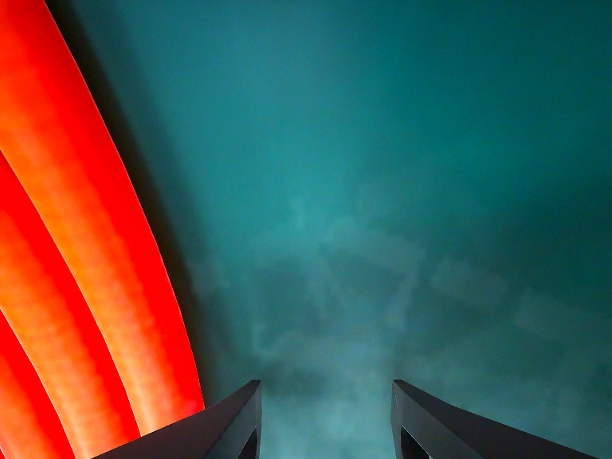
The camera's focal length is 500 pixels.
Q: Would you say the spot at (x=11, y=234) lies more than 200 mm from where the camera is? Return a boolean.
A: false
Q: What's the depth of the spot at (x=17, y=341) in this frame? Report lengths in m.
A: Close to 0.13 m.
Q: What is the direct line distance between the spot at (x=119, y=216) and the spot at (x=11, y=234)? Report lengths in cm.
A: Straight line: 2 cm.
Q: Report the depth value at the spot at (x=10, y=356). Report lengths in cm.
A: About 12 cm from the camera.
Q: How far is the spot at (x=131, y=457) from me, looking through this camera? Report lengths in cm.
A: The depth is 8 cm.
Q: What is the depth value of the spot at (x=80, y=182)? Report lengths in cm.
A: 9 cm from the camera.
